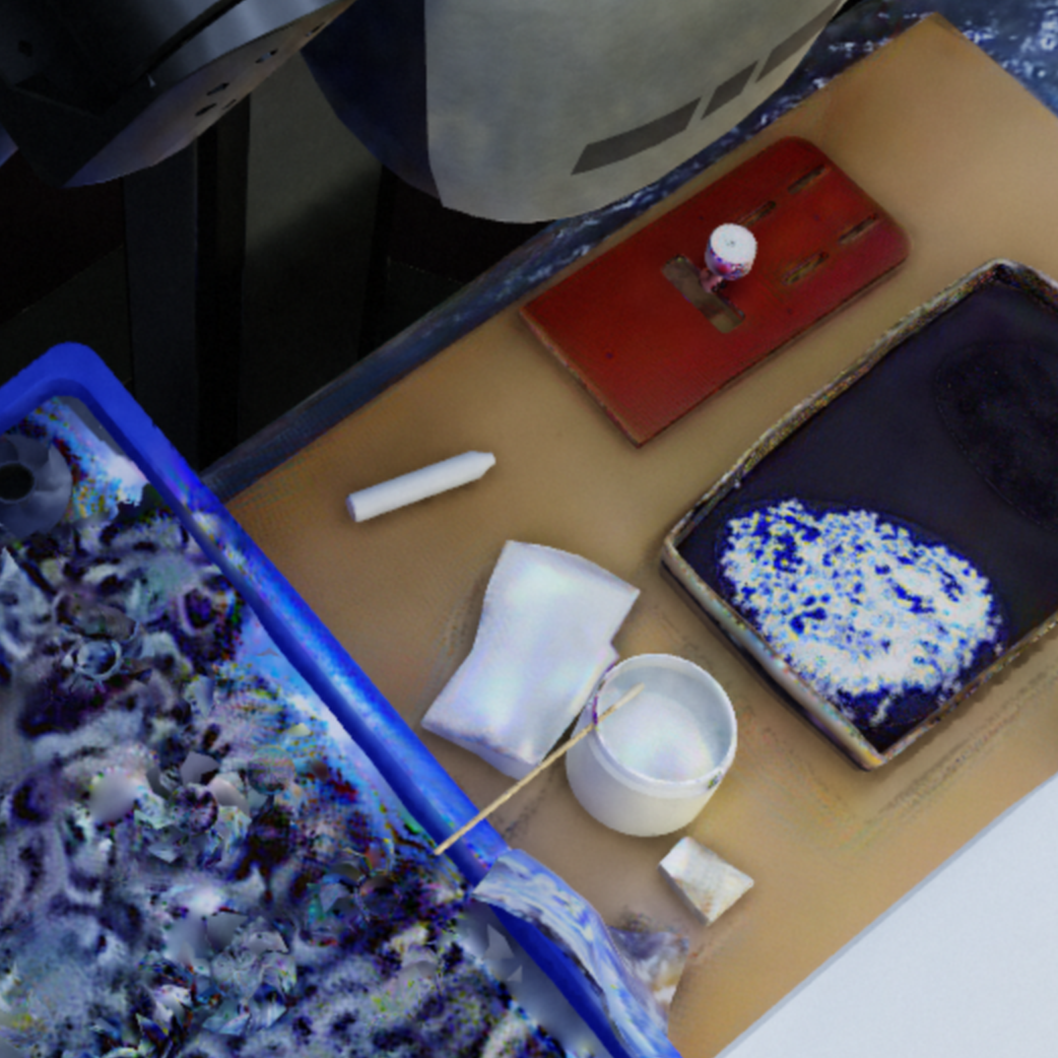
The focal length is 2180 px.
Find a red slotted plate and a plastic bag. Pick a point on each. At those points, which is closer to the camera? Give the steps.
Red slotted plate: pixel (640, 317), depth ≈ 116.8 cm
Plastic bag: pixel (567, 920), depth ≈ 94.3 cm
Depths: 94.3 < 116.8
Answer: plastic bag
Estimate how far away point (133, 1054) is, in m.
0.920
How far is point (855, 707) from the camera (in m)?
1.064
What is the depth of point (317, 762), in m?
1.002
